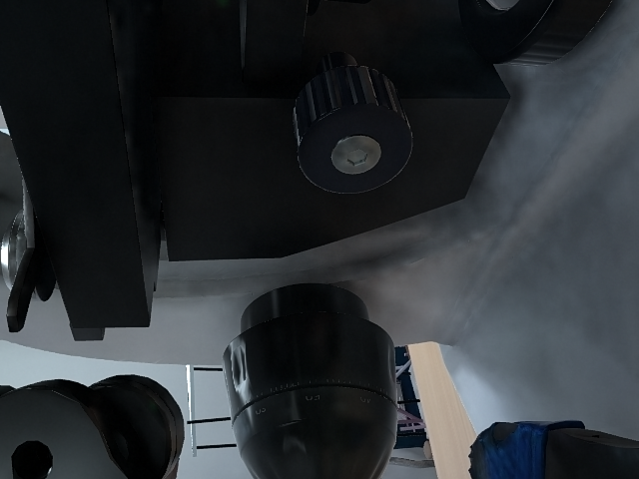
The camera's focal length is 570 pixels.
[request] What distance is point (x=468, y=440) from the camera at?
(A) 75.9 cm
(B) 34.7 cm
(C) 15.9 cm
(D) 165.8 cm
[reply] B
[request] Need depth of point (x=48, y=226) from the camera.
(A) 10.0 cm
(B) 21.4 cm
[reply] A
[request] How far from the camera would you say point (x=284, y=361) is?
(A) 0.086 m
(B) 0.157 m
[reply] B
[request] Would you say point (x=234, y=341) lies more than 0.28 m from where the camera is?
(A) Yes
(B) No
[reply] B
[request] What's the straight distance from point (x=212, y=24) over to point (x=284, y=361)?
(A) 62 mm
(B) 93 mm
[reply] B
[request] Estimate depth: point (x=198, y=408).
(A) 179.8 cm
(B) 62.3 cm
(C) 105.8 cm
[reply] A
